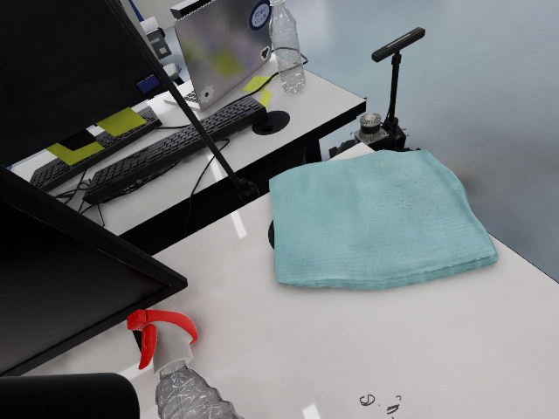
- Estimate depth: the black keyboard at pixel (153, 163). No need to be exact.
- 0.48m
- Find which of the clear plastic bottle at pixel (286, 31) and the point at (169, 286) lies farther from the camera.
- the clear plastic bottle at pixel (286, 31)
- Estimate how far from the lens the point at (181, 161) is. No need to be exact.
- 0.52m
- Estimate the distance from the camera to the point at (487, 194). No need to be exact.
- 1.09m
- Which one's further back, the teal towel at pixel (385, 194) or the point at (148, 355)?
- the teal towel at pixel (385, 194)
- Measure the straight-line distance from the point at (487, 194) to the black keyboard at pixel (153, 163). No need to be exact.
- 1.42m
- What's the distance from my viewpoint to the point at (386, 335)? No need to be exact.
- 0.23m
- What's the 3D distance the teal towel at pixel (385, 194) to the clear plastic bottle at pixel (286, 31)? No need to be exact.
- 0.40m
